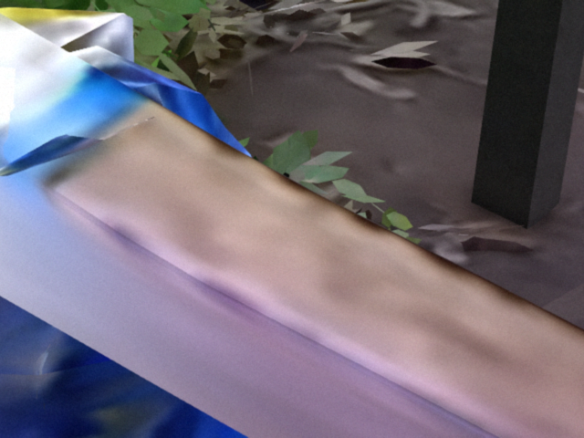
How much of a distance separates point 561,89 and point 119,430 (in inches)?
34.80

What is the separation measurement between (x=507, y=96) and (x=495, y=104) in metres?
0.012

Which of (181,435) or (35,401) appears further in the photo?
(181,435)

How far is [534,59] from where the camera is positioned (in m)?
1.425

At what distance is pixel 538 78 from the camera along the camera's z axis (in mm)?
1430

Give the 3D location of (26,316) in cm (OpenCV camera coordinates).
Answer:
(-6.3, 2.3, 55.7)

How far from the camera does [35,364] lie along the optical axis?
22.33 inches

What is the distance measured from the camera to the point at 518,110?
4.761ft

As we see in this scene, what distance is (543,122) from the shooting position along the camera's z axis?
1444 mm

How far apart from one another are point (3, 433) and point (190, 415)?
53 mm

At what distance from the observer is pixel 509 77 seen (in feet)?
4.734

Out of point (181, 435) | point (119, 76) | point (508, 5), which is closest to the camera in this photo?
point (119, 76)

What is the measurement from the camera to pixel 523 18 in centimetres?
141.6

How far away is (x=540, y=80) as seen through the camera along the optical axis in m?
1.430

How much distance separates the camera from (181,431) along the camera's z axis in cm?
61.4

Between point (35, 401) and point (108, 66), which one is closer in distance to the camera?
point (108, 66)

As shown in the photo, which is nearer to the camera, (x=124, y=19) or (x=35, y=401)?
(x=124, y=19)

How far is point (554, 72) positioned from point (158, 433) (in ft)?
2.793

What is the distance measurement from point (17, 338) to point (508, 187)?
94.6cm

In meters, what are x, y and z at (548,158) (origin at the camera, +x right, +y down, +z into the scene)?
(0.161, -0.038, 1.476)

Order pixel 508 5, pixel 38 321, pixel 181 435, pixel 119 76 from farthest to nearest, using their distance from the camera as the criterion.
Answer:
pixel 508 5 → pixel 181 435 → pixel 38 321 → pixel 119 76

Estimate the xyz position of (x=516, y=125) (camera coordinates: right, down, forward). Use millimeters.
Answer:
(139, -58, 1458)
